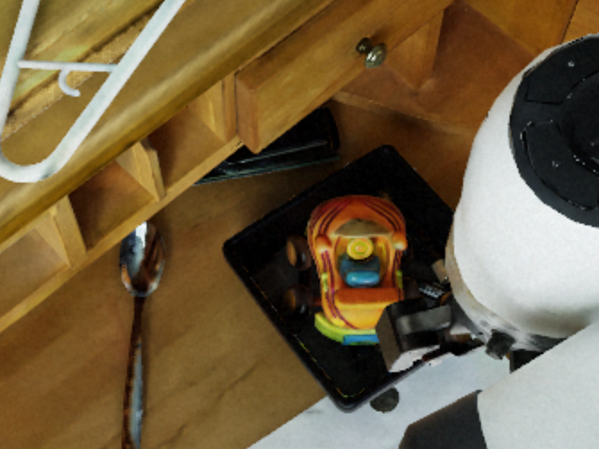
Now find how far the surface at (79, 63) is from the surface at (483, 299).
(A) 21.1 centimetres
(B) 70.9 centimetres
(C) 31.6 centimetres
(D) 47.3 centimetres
A
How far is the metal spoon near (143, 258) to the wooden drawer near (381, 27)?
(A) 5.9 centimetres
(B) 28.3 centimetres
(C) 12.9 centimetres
B
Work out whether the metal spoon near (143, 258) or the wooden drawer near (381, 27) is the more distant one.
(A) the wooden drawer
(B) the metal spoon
B
